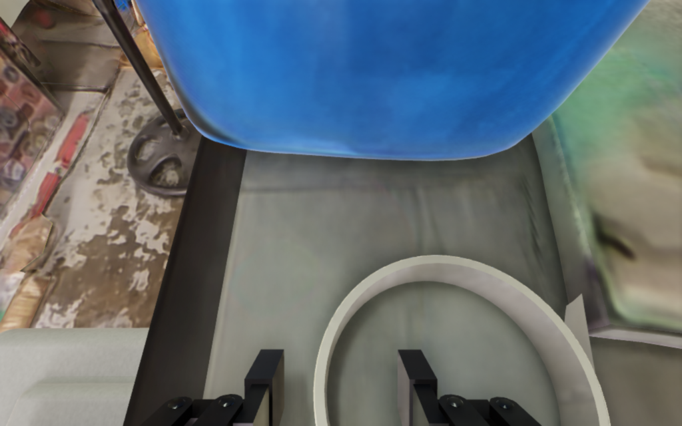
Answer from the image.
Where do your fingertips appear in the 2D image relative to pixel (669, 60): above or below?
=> Below.
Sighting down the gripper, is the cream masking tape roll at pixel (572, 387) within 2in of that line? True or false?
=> False.
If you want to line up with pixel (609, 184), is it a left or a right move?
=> Right.
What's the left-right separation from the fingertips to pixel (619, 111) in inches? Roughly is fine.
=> 5in to the right.
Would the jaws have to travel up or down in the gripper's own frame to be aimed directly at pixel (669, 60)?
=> Up.
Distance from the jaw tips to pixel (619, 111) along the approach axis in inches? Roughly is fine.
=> Approximately 2in.
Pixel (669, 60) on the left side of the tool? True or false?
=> False.
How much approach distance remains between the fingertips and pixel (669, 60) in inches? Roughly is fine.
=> Approximately 3in.
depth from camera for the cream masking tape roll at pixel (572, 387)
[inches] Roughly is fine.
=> Approximately 4in.
